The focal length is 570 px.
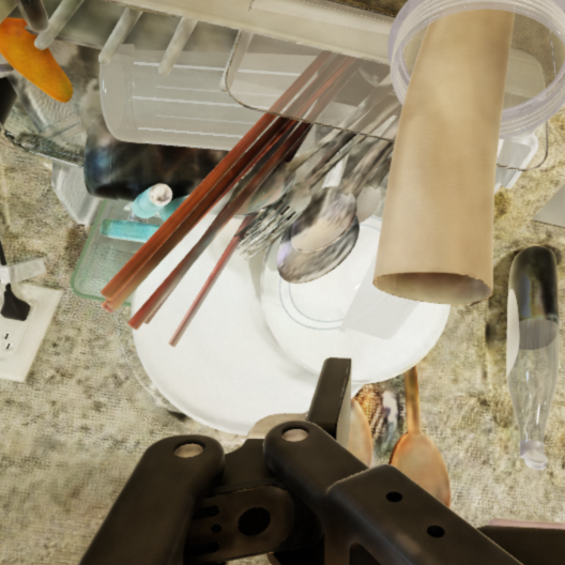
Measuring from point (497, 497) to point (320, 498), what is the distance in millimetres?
676

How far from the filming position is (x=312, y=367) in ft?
1.87

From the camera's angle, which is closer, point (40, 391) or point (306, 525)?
point (306, 525)

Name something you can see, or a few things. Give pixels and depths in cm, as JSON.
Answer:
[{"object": "light tan cylinder", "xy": [442, 151], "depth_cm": 26.2}, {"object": "translucent plastic kitchenware", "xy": [255, 80], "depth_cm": 36.8}]

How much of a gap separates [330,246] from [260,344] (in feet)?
0.81

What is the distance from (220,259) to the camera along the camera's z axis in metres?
0.39

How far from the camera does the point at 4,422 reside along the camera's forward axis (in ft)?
2.26

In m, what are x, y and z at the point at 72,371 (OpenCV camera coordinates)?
(-0.232, 0.100, 0.713)

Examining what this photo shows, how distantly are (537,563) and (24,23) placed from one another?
46.6 cm

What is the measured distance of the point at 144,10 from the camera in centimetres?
41.7

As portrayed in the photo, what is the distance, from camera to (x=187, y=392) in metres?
0.58

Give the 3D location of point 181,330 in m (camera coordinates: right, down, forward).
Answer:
(-0.060, 0.029, 0.378)

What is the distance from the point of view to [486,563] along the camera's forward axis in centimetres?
7.1

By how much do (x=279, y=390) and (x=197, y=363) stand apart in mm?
86

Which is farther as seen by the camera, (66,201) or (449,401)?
(449,401)

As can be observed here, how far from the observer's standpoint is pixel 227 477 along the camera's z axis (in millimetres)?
109

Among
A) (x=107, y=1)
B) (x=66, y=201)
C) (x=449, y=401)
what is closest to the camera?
(x=107, y=1)

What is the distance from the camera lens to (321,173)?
385mm
